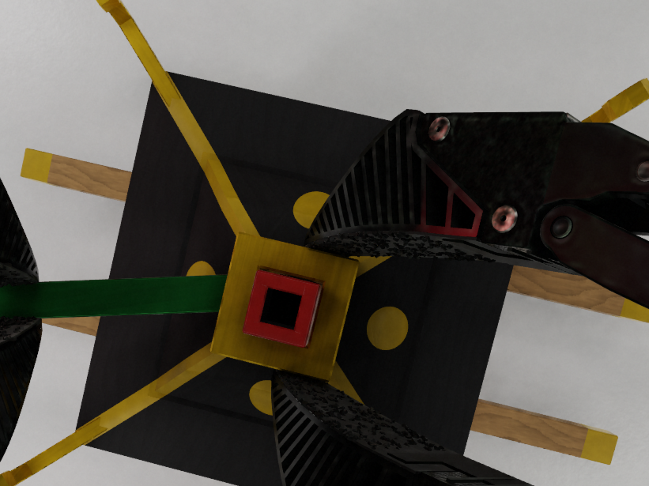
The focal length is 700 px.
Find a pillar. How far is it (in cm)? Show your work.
Position in the image: (289, 318)
Opposite edges: (274, 340), (289, 276)
Size in pixels = sqrt((289 - 274)^2 + (340 - 276)^2) = 66 px
Actual size ≈ 1.6 cm
Depth = focal length * actual size / size in pixels = 700 * 1.6 / 66 = 17.0 cm
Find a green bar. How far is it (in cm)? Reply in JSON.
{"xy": [68, 302], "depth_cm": 19.0}
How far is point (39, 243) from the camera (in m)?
0.389
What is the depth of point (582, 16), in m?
0.356
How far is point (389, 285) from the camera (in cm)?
20.1
